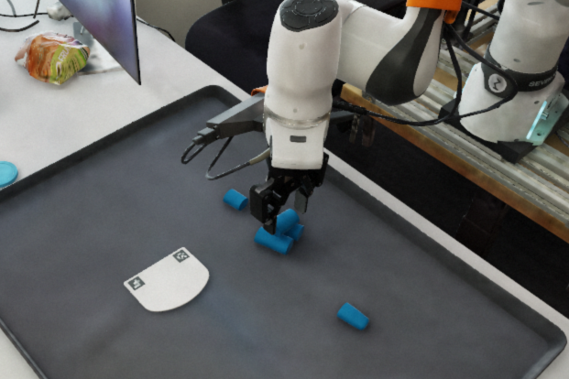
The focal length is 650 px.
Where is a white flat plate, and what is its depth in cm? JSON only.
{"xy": [160, 290], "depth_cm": 101.1}
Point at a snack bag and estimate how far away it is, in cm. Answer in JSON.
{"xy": [40, 57], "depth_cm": 134.2}
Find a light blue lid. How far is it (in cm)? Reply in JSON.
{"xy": [8, 174], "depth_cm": 117.1}
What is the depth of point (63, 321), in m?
0.975
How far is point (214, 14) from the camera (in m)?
1.924
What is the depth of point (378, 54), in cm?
78.5
